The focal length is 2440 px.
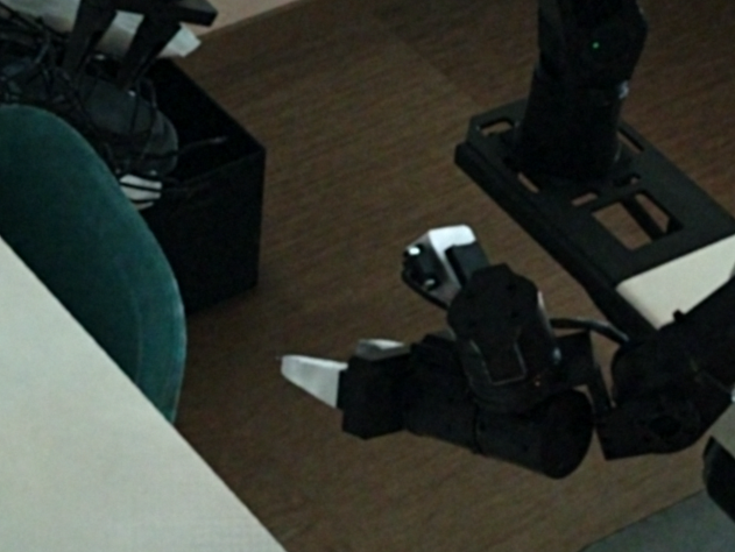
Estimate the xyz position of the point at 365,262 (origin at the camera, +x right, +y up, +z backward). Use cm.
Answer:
(-0.3, 1.7, -302.9)

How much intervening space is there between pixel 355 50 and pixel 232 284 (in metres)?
0.540

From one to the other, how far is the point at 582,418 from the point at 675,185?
59.0 cm

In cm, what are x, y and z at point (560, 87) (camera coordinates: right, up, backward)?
(15.8, 15.4, -198.8)

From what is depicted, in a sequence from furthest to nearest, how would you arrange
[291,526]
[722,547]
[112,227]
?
1. [291,526]
2. [722,547]
3. [112,227]

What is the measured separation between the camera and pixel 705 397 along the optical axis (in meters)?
1.462

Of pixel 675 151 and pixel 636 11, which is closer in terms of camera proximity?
pixel 636 11

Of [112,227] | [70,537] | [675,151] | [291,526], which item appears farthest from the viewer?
[675,151]

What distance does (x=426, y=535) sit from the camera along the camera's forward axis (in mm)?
2699

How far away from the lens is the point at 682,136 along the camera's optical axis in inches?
128.70

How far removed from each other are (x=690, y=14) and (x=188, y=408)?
1082 mm

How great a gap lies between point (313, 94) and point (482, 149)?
1230 millimetres

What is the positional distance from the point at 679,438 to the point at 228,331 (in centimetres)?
148.7

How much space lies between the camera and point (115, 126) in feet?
9.076

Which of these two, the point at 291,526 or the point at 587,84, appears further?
the point at 291,526

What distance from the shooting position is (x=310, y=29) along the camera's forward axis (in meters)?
3.369

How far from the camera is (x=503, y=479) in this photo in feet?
9.092

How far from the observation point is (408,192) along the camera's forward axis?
3.136 m

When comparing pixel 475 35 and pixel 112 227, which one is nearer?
pixel 112 227

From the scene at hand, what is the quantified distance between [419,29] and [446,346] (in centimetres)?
191.8

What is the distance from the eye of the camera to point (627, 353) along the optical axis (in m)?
1.493

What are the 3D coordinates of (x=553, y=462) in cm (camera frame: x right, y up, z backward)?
(11.3, -11.3, -148.1)

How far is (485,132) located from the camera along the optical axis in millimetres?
3243
